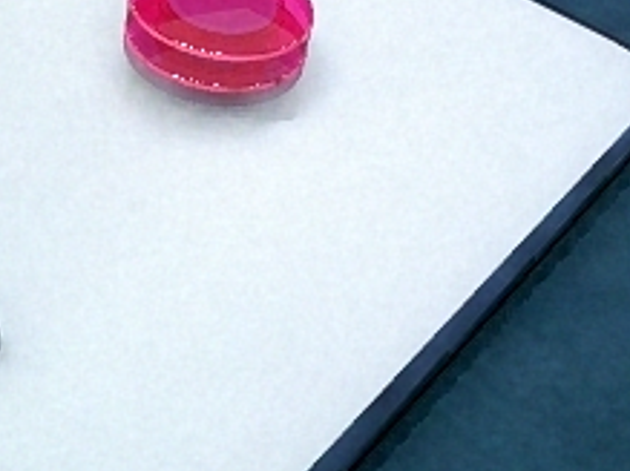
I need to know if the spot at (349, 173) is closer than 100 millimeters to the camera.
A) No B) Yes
A
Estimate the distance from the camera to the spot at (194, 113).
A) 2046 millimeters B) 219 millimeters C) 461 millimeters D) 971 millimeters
B
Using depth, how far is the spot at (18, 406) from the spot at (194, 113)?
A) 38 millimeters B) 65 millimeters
B
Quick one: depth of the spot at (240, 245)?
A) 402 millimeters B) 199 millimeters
B
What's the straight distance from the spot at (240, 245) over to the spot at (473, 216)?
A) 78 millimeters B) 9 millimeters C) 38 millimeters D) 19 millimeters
C
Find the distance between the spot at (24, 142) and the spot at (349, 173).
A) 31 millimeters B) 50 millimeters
B
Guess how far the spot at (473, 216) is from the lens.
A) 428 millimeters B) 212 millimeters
B
